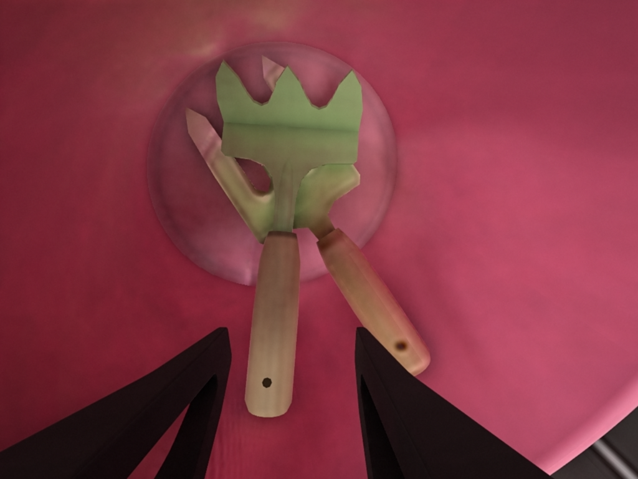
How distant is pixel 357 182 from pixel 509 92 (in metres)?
0.076

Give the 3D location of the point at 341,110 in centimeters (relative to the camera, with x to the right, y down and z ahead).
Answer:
(1.1, -6.3, 15.1)

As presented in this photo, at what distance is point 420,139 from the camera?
182 mm

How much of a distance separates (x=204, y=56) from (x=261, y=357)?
0.449 feet

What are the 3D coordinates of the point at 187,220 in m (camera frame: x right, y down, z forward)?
(-0.084, -0.012, 0.200)

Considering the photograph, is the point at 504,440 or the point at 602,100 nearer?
the point at 602,100

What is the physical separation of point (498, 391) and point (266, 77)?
192 millimetres

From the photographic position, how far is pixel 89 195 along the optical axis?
107 mm

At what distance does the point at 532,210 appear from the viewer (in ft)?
0.434

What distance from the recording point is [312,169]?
0.541 ft

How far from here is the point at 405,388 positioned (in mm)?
63

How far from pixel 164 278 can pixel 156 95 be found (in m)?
0.093

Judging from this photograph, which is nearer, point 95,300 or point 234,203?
point 95,300

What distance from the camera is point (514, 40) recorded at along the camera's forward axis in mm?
86

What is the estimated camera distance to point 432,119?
16.0 centimetres

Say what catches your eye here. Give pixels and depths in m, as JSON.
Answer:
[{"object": "green hand rake", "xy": [285, 143], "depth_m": 0.162}]

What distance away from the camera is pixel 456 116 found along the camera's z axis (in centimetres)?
14.3

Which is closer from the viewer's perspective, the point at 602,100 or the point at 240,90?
the point at 602,100
